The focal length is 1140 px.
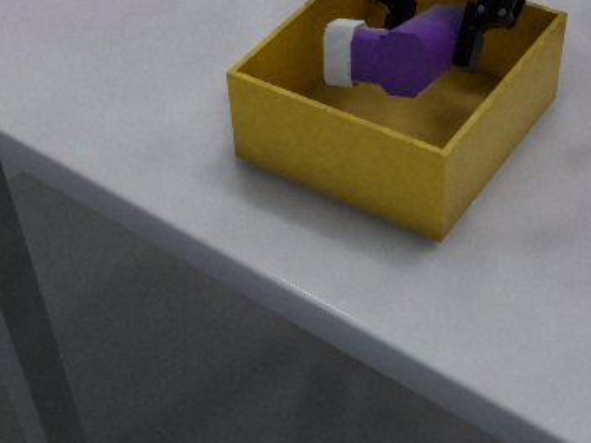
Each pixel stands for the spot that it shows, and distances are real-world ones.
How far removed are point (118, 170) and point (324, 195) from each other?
10.8 centimetres

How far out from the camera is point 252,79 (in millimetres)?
543

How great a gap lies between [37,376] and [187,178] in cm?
47.7

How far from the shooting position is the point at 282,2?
27.02 inches

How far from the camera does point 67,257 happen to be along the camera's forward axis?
159.1 centimetres

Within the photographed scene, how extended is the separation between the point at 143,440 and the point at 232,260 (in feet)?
2.872

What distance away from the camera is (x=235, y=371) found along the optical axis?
143.1 cm

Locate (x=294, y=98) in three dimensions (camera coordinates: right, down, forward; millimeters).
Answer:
(0, -58, 531)

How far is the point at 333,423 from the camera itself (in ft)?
4.482

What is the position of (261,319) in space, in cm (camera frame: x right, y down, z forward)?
(-4.5, 12.9, 149.1)

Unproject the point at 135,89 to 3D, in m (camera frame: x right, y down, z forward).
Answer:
(-0.088, -0.073, 0.631)

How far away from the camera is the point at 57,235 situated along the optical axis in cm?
162.3

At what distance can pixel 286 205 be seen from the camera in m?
0.559

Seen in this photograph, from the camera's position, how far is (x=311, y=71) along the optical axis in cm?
61.4

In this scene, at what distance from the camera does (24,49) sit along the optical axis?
664 millimetres

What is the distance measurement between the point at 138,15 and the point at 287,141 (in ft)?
0.587
